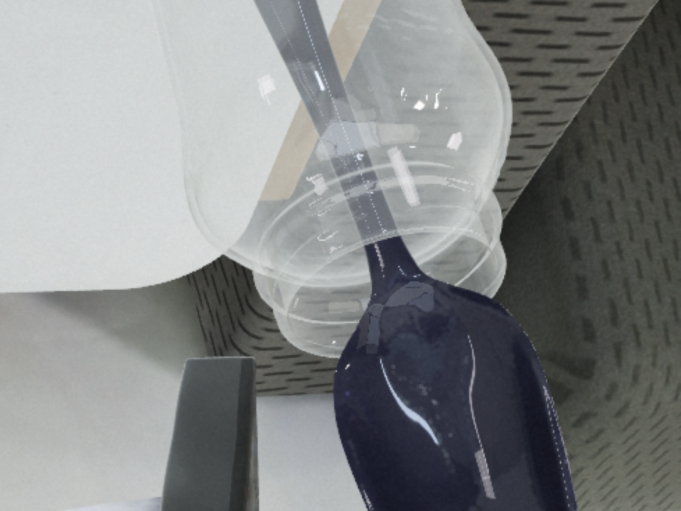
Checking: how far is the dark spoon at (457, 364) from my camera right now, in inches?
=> around 16 inches
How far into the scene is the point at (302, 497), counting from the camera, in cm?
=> around 88 centimeters
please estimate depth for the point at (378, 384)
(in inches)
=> around 16 inches
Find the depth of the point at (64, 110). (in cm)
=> around 56 centimeters
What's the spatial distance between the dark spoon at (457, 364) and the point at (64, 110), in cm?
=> around 22 centimeters
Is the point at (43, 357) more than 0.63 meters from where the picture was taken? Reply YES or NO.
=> YES
